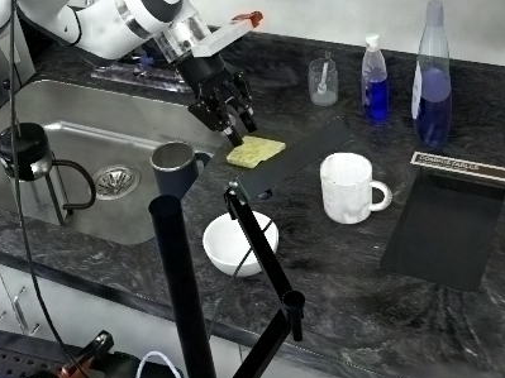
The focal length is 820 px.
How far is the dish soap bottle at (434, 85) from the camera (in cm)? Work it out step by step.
Real span ≈ 6.5 cm
Edge pixels: (412, 85), (450, 85)
Span in the image = 450 - 412 = 38 px
Distance = focal length · real span / span in the image = 820 · 6.5 / 38 = 140.3 cm
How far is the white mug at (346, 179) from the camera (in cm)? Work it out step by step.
Real span ≈ 11.3 cm
Edge pixels: (333, 154), (366, 217)
Span in the image = √((366 - 333)² + (217 - 154)²) = 71 px
Distance = focal length · real span / span in the image = 820 · 11.3 / 71 = 130.5 cm
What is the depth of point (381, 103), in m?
1.509
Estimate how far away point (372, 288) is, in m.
1.209
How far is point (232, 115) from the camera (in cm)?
162.9
